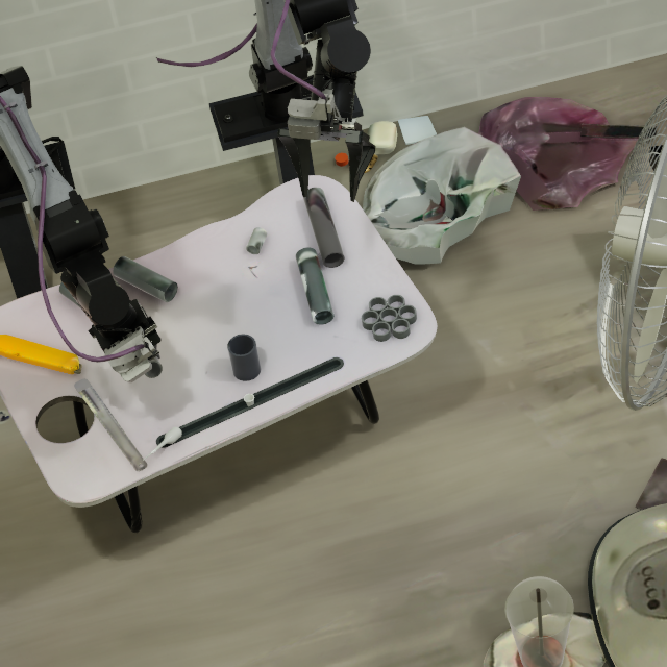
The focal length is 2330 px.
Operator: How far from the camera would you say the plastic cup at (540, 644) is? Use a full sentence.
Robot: The plastic cup at (540, 644) sits 10.4 feet from the camera.
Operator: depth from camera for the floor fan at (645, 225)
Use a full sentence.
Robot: Relative to the camera, the floor fan at (645, 225) sits at a depth of 8.5 feet.
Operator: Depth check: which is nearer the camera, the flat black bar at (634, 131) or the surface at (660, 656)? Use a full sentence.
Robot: Comparing the flat black bar at (634, 131) and the surface at (660, 656), the smaller distance from the camera belongs to the surface at (660, 656).
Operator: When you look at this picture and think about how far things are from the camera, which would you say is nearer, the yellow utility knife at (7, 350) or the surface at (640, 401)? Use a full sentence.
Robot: Between the yellow utility knife at (7, 350) and the surface at (640, 401), the one more in the foreground is the surface at (640, 401).
